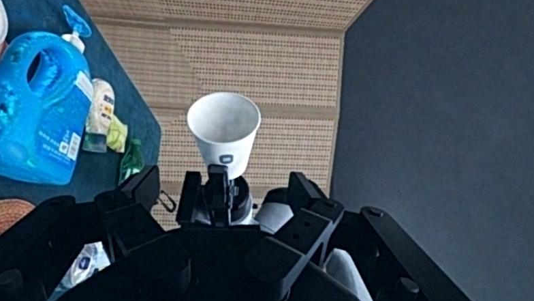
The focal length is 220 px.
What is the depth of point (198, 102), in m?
0.233
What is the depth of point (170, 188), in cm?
138.4
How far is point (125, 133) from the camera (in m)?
0.648
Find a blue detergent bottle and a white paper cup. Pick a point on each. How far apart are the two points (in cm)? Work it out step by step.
Blue detergent bottle: at (12, 114), depth ~ 26.2 cm
White paper cup: at (219, 129), depth ~ 27.6 cm
Offset across the image ~ 24.2 cm
Depth offset = 27.6 - 26.2 = 1.4 cm
Total distance = sqrt(offset across the image**2 + depth offset**2) = sqrt(24.2**2 + 1.4**2) = 24.2 cm
